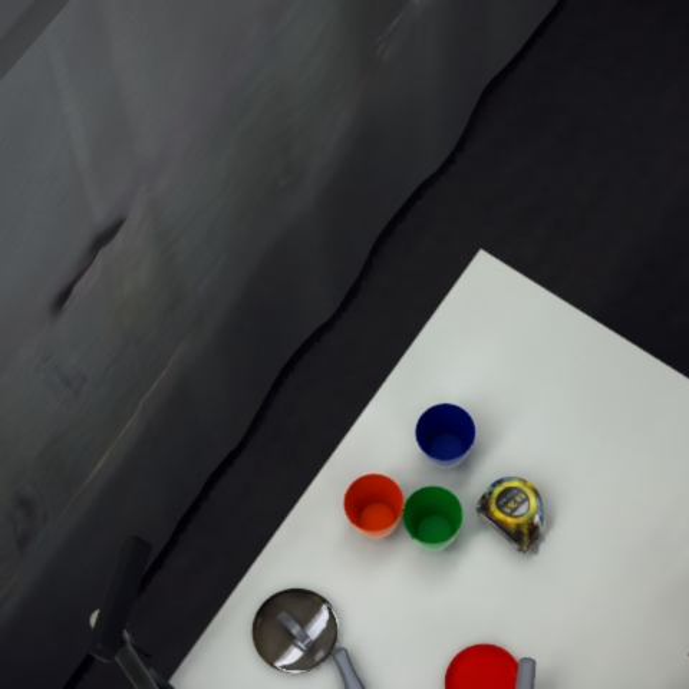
range to the orange cup at (363, 504): 417cm.
the blue cup at (439, 444) width across: 8cm.
the tape measure measured width: 9cm.
